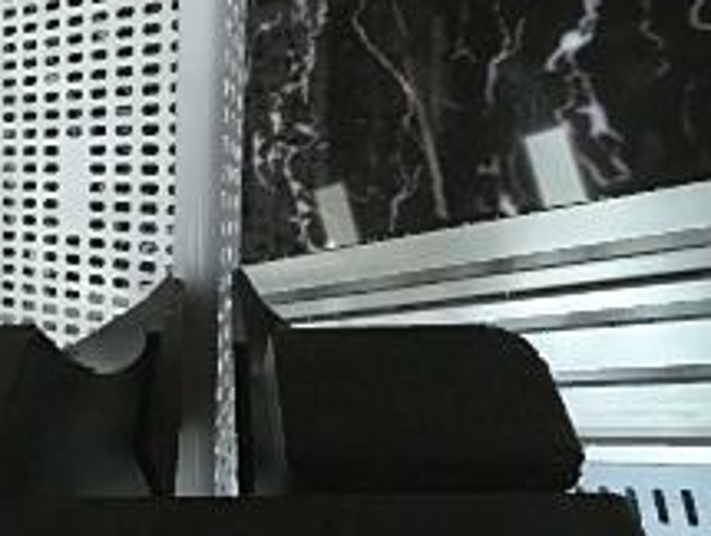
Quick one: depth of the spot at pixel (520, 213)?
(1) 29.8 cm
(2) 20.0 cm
1
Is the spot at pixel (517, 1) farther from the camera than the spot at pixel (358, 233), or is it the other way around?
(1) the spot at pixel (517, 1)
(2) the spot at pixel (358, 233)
2
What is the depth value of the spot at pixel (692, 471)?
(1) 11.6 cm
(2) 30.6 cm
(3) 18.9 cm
2
